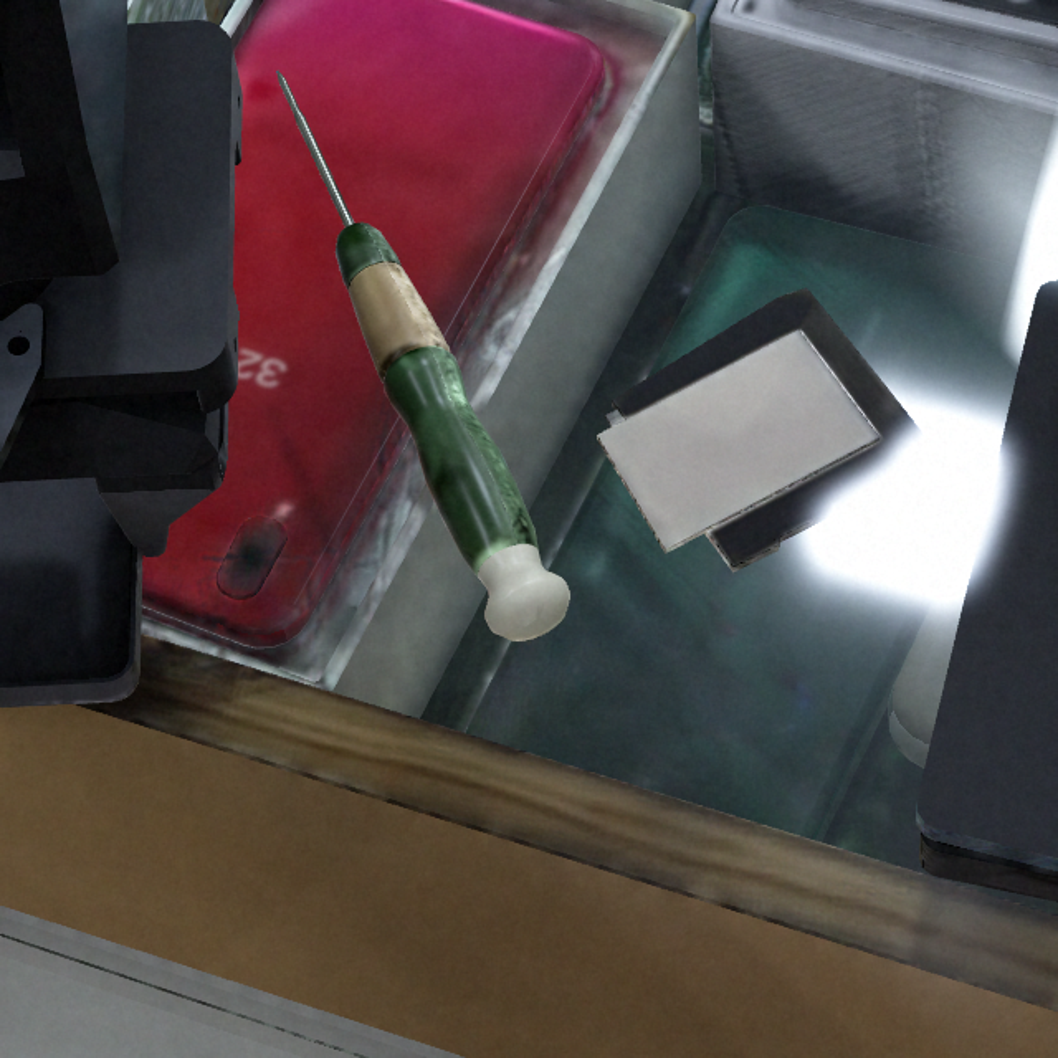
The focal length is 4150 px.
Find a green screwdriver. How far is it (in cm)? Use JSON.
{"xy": [488, 486], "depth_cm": 72.9}
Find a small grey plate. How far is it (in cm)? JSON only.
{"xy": [713, 448], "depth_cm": 74.3}
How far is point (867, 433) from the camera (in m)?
0.743
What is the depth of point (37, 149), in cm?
58.0
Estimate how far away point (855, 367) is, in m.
0.751
